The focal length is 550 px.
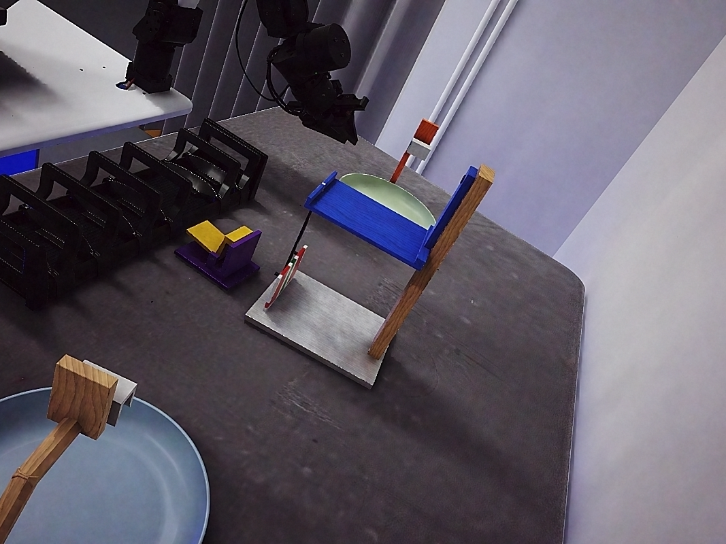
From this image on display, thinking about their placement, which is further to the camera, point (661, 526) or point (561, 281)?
point (561, 281)

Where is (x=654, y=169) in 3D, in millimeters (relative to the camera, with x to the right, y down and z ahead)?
(689, -242, 1292)

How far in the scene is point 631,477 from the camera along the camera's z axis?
56.7 cm

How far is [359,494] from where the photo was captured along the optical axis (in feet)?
1.742

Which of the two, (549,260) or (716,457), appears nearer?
(716,457)

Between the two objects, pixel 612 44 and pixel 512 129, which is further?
pixel 512 129

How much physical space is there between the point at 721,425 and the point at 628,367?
10.40 inches

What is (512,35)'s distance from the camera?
66.23 inches

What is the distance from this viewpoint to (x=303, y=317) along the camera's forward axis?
2.233 ft

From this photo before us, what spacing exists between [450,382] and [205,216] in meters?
0.400

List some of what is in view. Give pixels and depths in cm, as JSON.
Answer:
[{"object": "stand", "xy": [314, 310], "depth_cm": 70.1}, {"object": "purple yellow holder", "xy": [229, 256], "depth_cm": 65.6}, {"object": "light-brown wooden hook", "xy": [77, 408], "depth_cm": 29.9}, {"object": "orange bent rod", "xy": [423, 141], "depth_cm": 92.7}, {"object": "black plate rack", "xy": [50, 237], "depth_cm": 60.0}]

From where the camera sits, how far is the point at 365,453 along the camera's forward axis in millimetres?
573

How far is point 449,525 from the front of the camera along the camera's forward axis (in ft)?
1.795

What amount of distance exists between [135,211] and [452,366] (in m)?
0.460

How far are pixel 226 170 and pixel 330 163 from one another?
0.954ft

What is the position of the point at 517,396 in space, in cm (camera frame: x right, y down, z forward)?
(21.4, 17.2, 76.2)

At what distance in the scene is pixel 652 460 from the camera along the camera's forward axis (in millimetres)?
550

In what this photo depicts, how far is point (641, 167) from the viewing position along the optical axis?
1.447 m
